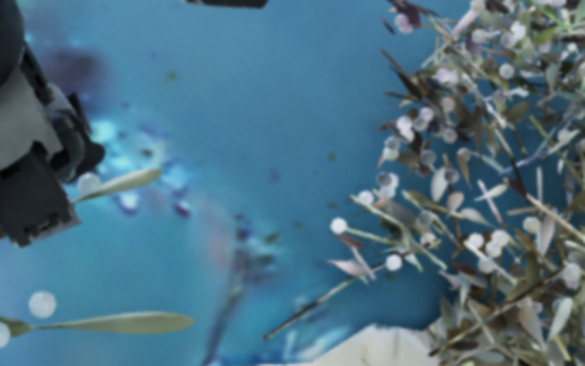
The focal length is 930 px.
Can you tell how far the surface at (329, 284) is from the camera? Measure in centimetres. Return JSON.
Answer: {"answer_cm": 56.0}
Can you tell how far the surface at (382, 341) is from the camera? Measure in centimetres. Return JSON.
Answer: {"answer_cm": 53.8}
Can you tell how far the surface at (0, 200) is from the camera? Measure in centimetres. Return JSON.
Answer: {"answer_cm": 29.8}
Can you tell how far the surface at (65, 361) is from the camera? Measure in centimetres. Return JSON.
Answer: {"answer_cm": 47.2}
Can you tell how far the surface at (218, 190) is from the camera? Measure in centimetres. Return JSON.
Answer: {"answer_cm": 57.2}
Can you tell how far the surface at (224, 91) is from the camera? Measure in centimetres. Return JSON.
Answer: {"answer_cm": 62.5}
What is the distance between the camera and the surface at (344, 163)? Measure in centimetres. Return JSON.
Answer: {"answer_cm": 62.4}
